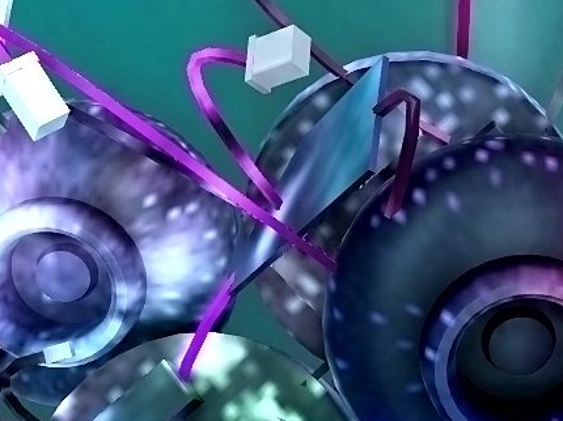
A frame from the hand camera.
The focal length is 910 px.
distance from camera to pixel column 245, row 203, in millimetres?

Depth: 95 millimetres.

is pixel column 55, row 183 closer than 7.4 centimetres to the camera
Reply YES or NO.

NO

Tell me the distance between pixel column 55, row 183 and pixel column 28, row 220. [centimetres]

My estimate is 0.6 centimetres.

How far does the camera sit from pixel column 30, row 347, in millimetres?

Its depth is about 117 millimetres.

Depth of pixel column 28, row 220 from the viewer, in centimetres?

Pixel column 28, row 220 sits about 11.1 centimetres away.

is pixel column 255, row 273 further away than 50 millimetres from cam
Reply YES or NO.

YES

